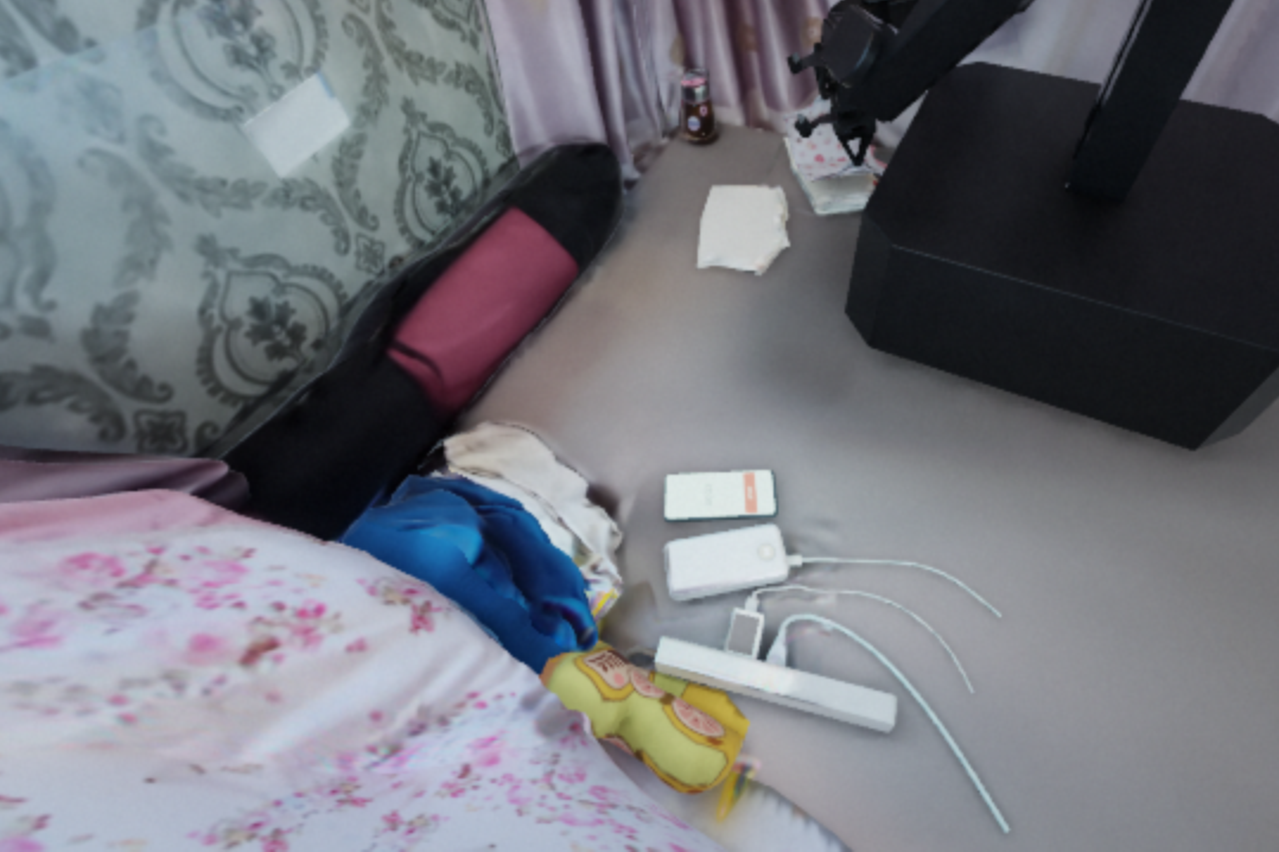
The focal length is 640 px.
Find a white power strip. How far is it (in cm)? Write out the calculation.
Location: (715, 665)
Edges: (657, 653), (894, 714)
Span in the image = sqrt((894 - 657)^2 + (714 - 653)^2) = 245 px
Actual span ≈ 26.5 cm
Depth = focal length * actual span / span in the image = 640 * 26.5 / 245 = 69.2 cm
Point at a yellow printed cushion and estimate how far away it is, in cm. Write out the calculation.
Location: (603, 689)
Edges: (567, 652), (732, 763)
Span in the image = sqrt((732 - 567)^2 + (763 - 652)^2) = 199 px
Actual span ≈ 20.6 cm
Depth = focal length * actual span / span in the image = 640 * 20.6 / 199 = 66.3 cm
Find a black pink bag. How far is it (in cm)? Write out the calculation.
Location: (452, 326)
Edges: (379, 288), (483, 387)
Span in the image = sqrt((483 - 379)^2 + (387 - 288)^2) = 144 px
Actual span ≈ 21.1 cm
Depth = focal length * actual span / span in the image = 640 * 21.1 / 144 = 93.8 cm
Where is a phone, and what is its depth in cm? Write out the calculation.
Location: (710, 487)
Edges: (664, 498), (775, 493)
Span in the image = sqrt((775 - 664)^2 + (498 - 493)^2) = 111 px
Actual span ≈ 15.3 cm
Depth = focal length * actual span / span in the image = 640 * 15.3 / 111 = 88.2 cm
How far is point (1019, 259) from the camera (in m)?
0.863
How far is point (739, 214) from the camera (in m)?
1.298
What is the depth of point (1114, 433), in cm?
97.8
